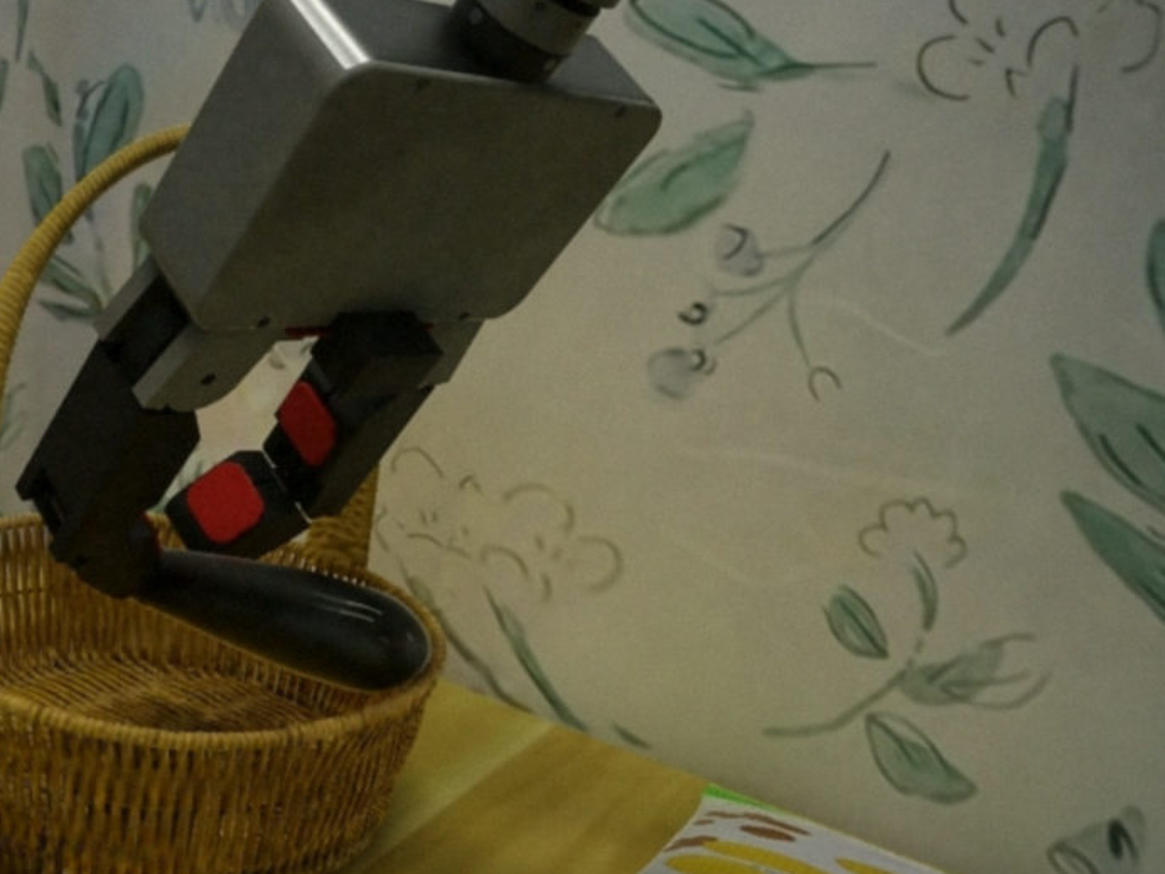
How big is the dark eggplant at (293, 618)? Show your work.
Real size ~ 12.6 cm
Edges: (156, 577), (427, 659)
Size in the image = sqrt((427 - 156)**2 + (659 - 577)**2) = 283 px
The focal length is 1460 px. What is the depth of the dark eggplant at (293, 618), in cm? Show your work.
Distance from the camera = focal length * real size / size in the image = 1460 * 12.6 / 283 = 65.0 cm
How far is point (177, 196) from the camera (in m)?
0.486
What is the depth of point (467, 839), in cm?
66.9
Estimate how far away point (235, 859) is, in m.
0.576
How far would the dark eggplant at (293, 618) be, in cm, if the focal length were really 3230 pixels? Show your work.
Distance from the camera = focal length * real size / size in the image = 3230 * 12.6 / 283 = 143.8 cm
